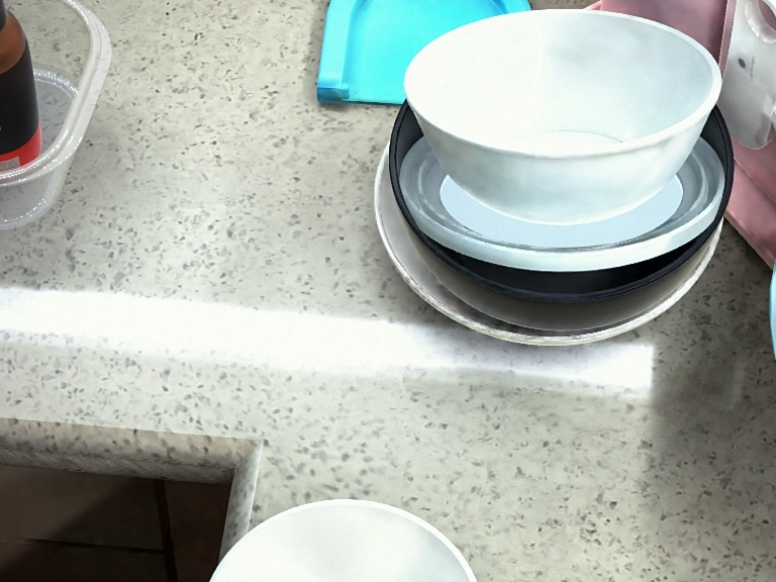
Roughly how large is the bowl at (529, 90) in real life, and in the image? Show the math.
Physical span ≈ 13.7 cm
Edge pixels: (416, 117), (707, 117)
Span in the image = 707 - 416 = 291 px
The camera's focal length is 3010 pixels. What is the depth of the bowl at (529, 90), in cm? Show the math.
Depth = focal length × physical span / span in the image = 3010 × 13.7 / 291 = 141.7 cm
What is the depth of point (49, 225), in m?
1.540
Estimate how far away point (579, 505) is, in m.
1.453
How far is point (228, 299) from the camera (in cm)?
151.7
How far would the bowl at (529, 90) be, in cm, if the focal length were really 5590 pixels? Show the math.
Depth = focal length × physical span / span in the image = 5590 × 13.7 / 291 = 263.2 cm
